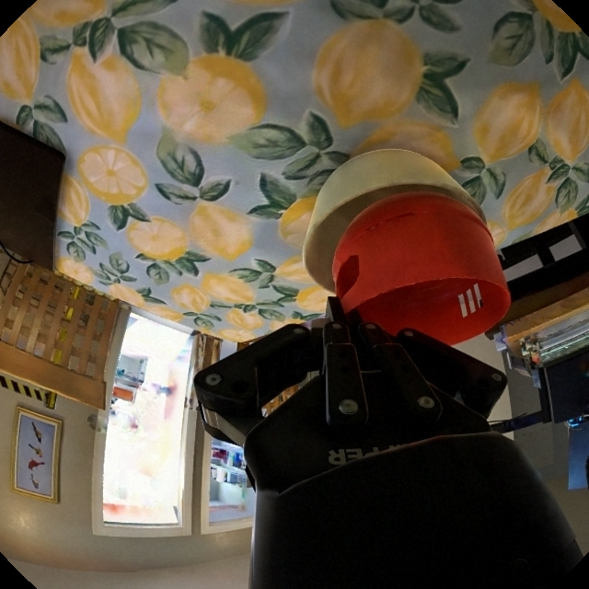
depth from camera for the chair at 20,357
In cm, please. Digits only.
45.6
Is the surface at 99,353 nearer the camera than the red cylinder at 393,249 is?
no
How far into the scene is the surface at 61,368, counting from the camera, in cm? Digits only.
54.2
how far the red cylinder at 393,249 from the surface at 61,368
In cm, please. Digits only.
85.6
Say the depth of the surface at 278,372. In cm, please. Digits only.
12.4
